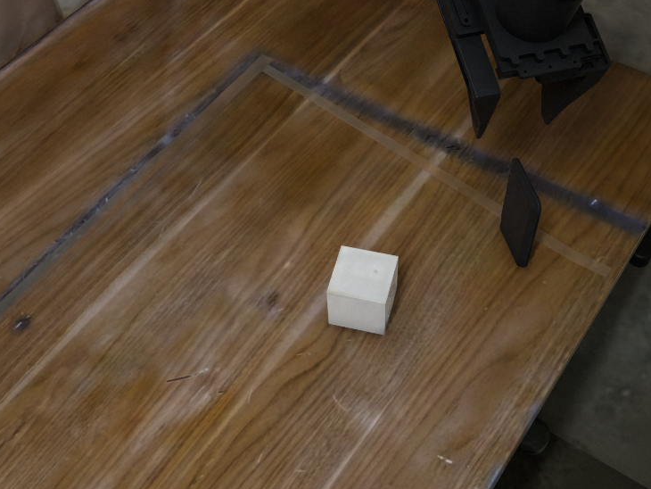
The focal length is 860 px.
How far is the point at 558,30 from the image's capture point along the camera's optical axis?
0.627 m

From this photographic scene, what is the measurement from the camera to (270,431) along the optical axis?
28.98 inches

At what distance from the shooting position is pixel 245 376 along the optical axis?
77.0 centimetres

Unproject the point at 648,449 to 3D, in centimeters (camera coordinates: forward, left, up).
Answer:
(148.7, -56.0, -35.4)

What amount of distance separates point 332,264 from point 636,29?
443 mm

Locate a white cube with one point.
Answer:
[366,285]

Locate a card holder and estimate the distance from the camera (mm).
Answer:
[519, 186], 778 mm

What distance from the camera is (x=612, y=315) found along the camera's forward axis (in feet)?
4.294

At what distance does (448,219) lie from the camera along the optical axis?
34.21 inches

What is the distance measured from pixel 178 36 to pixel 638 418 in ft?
3.201

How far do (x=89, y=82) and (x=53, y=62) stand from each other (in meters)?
0.063

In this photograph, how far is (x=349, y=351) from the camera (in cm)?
78.1

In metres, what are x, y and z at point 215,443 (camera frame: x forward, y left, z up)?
(0.731, 0.094, -0.170)

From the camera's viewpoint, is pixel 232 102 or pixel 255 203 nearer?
pixel 255 203

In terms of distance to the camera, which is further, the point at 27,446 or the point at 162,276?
the point at 162,276

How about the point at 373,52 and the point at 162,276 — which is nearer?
the point at 162,276

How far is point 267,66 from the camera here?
102.0 centimetres

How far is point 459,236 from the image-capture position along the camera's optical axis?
0.856 meters

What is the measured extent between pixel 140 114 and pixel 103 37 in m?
0.154
